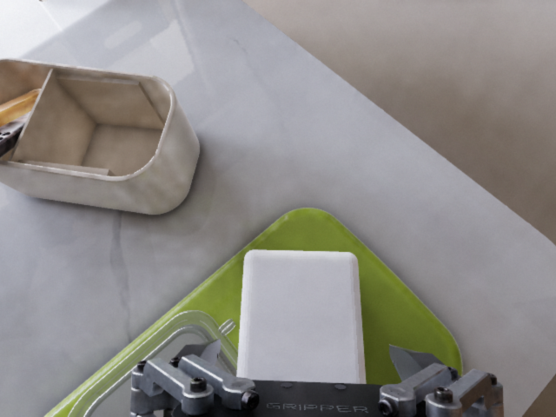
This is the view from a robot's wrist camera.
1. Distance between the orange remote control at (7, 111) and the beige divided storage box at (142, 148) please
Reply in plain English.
Straight line: 13.6 cm.
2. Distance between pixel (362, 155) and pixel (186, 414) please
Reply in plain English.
Straight line: 35.5 cm.
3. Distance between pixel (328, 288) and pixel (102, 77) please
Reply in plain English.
Straight line: 32.0 cm.
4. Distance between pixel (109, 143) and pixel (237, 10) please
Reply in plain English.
Straight line: 27.6 cm.
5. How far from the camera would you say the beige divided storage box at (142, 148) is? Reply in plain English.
Estimated at 41.9 cm.
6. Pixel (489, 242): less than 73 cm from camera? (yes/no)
yes
